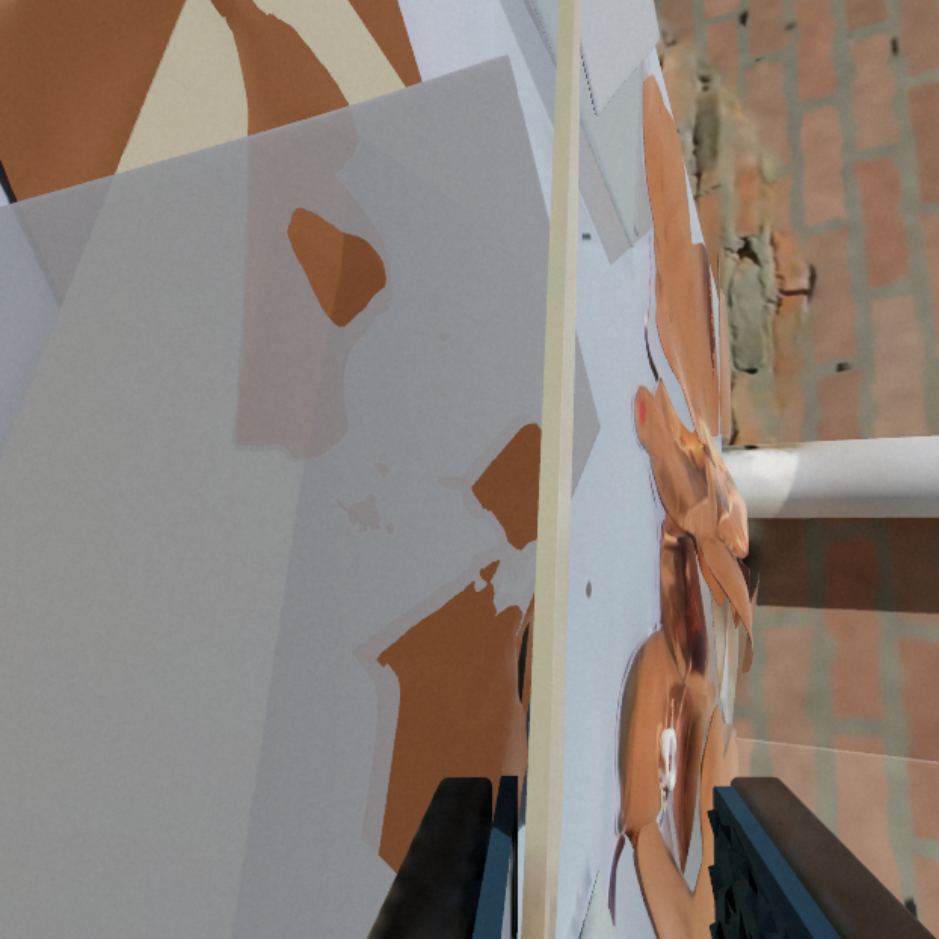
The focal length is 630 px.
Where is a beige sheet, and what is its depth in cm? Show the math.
Position in the image: (212, 107)
Edges: (154, 77), (247, 115)
Apparent span = sqrt((247 - 154)**2 + (115 - 77)**2) = 100 px
Real span ~ 1.7 cm
Distance from the camera = focal length * real span / apparent span = 630 * 1.7 / 100 = 10.7 cm
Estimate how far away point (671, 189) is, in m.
0.520
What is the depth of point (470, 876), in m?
0.053
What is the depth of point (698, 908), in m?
0.420
